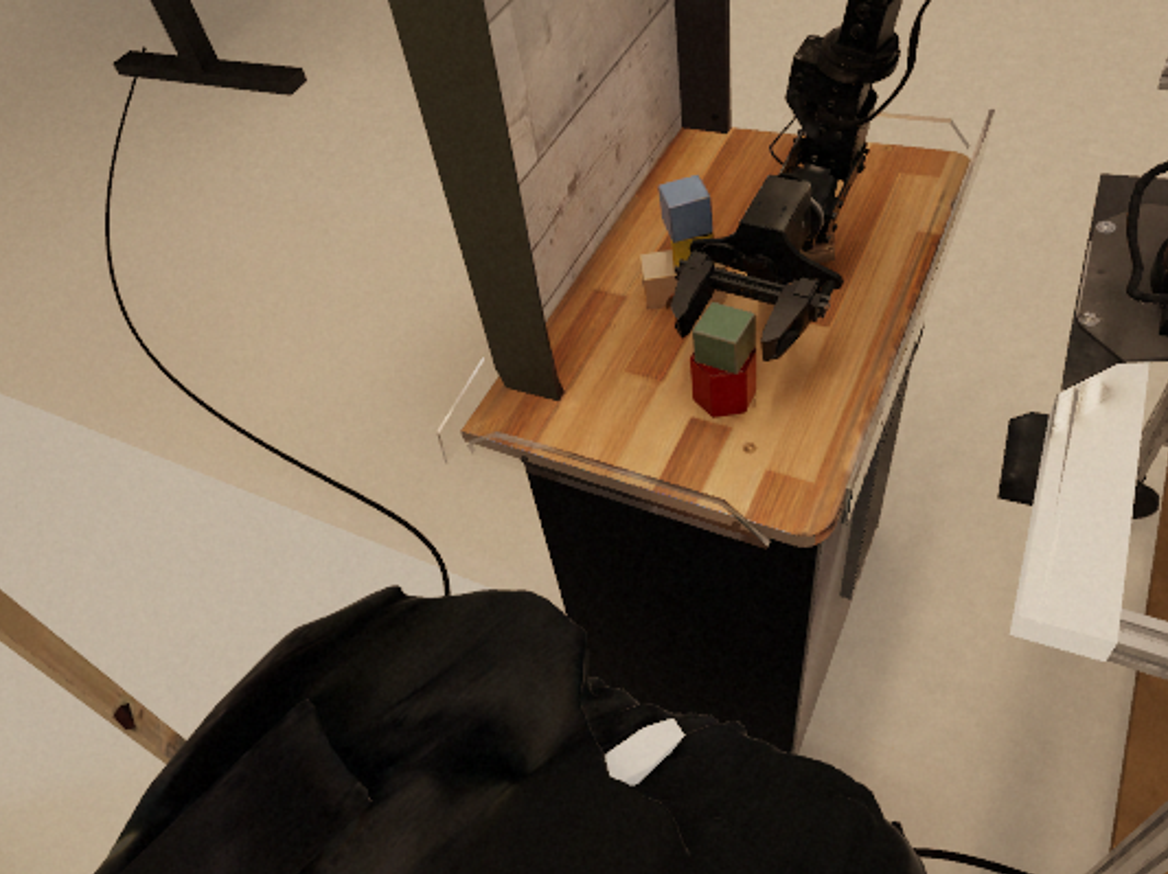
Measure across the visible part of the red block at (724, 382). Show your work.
Real size ≈ 4.0 cm
Opposite edges: (692, 386), (755, 380)
Size in pixels = √((755 − 692)² + (386 − 380)²) = 63 px
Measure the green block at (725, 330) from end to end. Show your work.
Real size ≈ 3.9 cm
Opposite edges: (716, 367), (732, 307)
Size in pixels = √((732 − 716)² + (367 − 307)²) = 62 px
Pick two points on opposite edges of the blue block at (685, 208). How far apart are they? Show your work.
Real size ≈ 4.0 cm
Opposite edges: (678, 179), (693, 236)
Size in pixels = √((693 − 678)² + (236 − 179)²) = 59 px
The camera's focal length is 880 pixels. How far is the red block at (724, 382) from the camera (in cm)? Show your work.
Depth = focal length × real size ÷ size in pixels = 880 × 4.0 ÷ 63 = 55.9 cm
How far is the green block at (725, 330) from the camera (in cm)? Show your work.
Depth = focal length × real size ÷ size in pixels = 880 × 3.9 ÷ 62 = 55.4 cm
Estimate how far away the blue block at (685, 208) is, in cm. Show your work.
Depth = focal length × real size ÷ size in pixels = 880 × 4.0 ÷ 59 = 59.7 cm
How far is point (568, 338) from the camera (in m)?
0.660
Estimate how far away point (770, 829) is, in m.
0.407
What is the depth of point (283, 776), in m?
0.450
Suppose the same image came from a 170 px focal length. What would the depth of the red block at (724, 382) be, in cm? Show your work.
Depth = focal length × real size ÷ size in pixels = 170 × 4.0 ÷ 63 = 10.8 cm
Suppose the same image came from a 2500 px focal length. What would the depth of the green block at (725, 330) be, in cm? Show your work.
Depth = focal length × real size ÷ size in pixels = 2500 × 3.9 ÷ 62 = 157.3 cm
